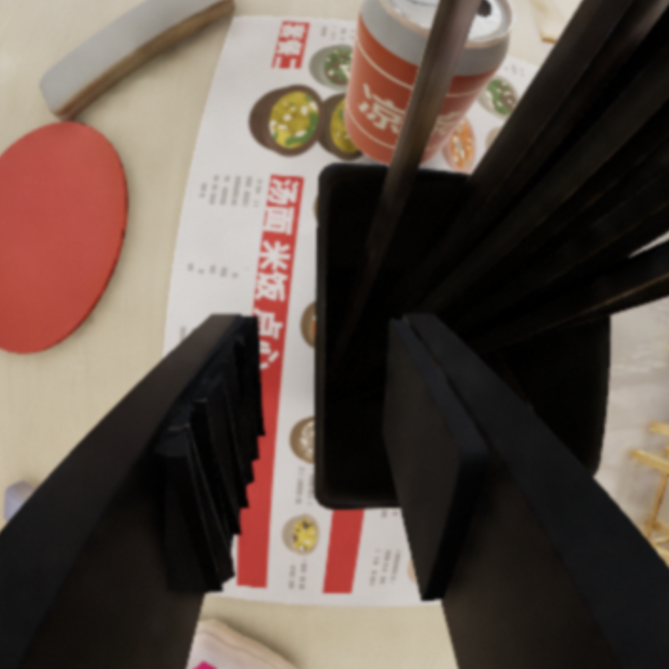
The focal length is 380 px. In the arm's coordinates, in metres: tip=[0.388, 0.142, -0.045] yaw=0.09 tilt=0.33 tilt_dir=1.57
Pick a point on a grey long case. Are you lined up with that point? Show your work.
Grey long case: at (196, 10)
Spot straight below the gripper: (321, 375)
Gap right in the image ≈ -0.091 m
Gap up in the image ≈ 0.244 m
Image right, in the arm's axes = (cos(yaw), sin(yaw)) = (cos(0.09), sin(0.09)) = (0.996, 0.090)
Image up, in the arm's axes = (-sin(yaw), cos(yaw)) = (-0.090, 0.996)
Move = gap right × image right + gap up × image up = -0.091 × (0.996, 0.090) + 0.244 × (-0.090, 0.996) = (-0.113, 0.235) m
Goal = tip + move = (0.388, 0.142) + (-0.113, 0.235) = (0.275, 0.377) m
Length of the move = √((-0.113)² + 0.235²) = 0.261 m
Lined up (within 0.02 m)? 0.261 ≥ 0.02, so no
